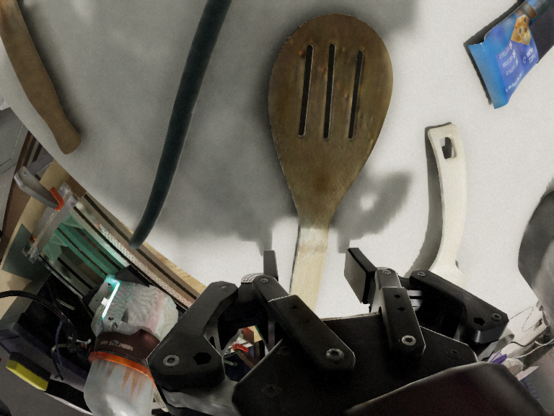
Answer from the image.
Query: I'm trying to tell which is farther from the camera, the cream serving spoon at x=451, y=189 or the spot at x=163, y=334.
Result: the spot at x=163, y=334
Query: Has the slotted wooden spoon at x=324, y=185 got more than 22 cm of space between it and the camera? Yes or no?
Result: no
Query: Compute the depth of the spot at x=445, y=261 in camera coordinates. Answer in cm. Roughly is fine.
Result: ~17 cm
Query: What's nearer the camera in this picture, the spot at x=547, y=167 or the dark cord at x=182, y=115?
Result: the dark cord at x=182, y=115
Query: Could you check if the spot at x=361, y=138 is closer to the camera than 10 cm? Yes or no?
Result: no
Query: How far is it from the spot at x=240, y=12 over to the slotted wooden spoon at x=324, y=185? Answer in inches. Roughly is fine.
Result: ~4 in
